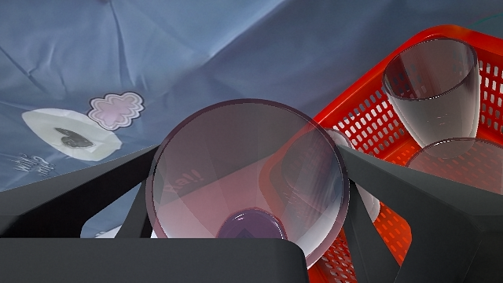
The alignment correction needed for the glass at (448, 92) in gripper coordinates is 6.5 in right and 0.6 in down.
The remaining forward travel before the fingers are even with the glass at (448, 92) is 4.7 in.
